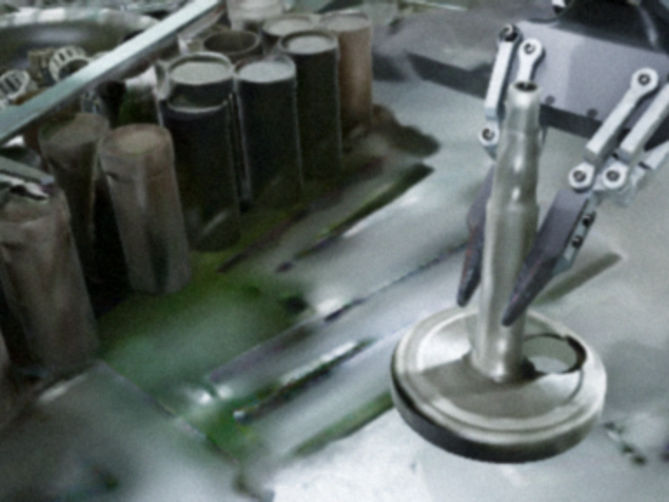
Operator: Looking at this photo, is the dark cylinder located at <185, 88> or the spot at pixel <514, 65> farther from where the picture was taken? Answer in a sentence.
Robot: Between the dark cylinder located at <185, 88> and the spot at pixel <514, 65>, the greater distance from the camera belongs to the dark cylinder located at <185, 88>.
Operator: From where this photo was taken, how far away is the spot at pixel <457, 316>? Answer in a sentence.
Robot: The z-distance from the camera to the spot at pixel <457, 316> is 45.1 centimeters.
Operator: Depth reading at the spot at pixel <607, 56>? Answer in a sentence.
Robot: From the lens, the spot at pixel <607, 56> is about 38.7 centimeters away.
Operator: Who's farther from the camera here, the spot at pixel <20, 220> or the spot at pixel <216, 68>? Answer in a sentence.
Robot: From the camera's viewpoint, the farther of the spot at pixel <20, 220> and the spot at pixel <216, 68> is the spot at pixel <216, 68>.
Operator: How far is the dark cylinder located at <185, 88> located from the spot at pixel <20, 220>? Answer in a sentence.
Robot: The straight-line distance between the dark cylinder located at <185, 88> and the spot at pixel <20, 220> is 13.3 centimeters.
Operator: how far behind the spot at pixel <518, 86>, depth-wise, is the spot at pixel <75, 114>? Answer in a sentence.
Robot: With the spot at pixel <518, 86> set to zero depth, the spot at pixel <75, 114> sits at 20.7 centimeters.
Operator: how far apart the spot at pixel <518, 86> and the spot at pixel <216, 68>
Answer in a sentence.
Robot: A straight line from the spot at pixel <518, 86> to the spot at pixel <216, 68> would be 26.9 centimeters long.
